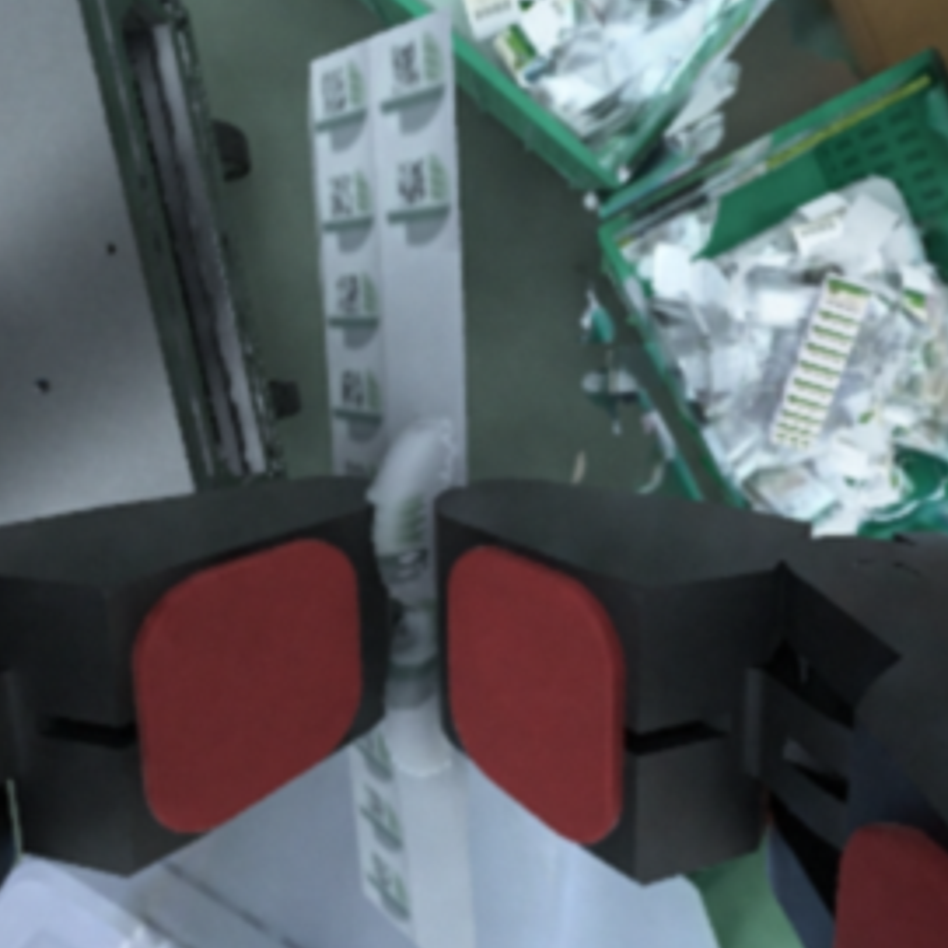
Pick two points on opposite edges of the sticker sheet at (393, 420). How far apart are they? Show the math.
True span ≈ 19.0 cm
Edges: (378, 34), (415, 943)
Span in the image = √((415 - 378)² + (943 - 34)²) = 910 px
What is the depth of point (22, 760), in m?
0.07
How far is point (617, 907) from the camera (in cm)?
53.2
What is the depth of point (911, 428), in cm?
69.4
